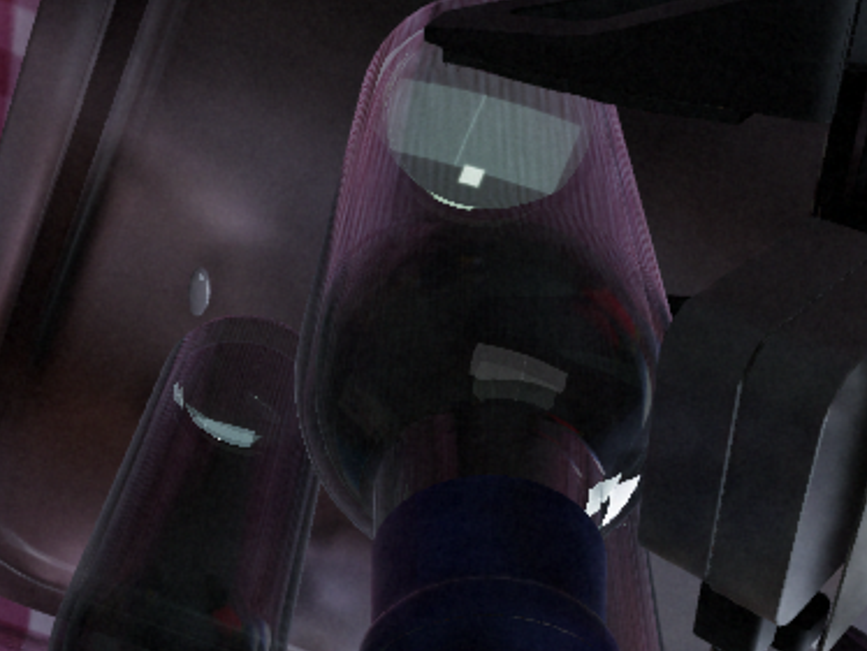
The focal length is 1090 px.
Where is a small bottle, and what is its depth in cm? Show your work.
Pixel: (170, 552)
Endpoints: (83, 550), (296, 597)
Span in pixels = √((296 − 83)² + (597 − 550)²) = 218 px
Real span ≈ 4.6 cm
Depth = focal length × real span ÷ span in pixels = 1090 × 4.6 ÷ 218 = 23.0 cm
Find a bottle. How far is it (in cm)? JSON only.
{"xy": [487, 327], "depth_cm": 14.2}
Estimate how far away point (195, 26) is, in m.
0.253
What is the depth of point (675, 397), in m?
0.135
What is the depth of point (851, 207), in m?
0.184
